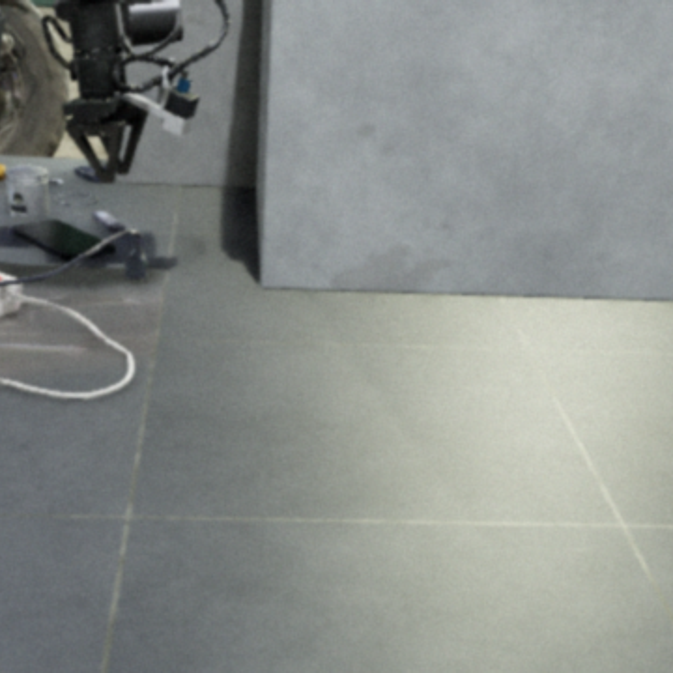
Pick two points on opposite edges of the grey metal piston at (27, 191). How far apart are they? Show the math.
Physical span ≈ 7.3 cm
Endpoints: (27, 164), (27, 218)
Apparent span = 218 - 164 = 54 px
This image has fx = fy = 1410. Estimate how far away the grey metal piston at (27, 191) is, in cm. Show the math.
Depth = focal length · physical span / apparent span = 1410 · 7.3 / 54 = 190.6 cm
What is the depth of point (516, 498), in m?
1.20
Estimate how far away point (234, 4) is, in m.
2.04
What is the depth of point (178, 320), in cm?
157.1
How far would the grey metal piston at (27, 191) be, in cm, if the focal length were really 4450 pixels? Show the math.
Depth = focal length · physical span / apparent span = 4450 · 7.3 / 54 = 601.6 cm
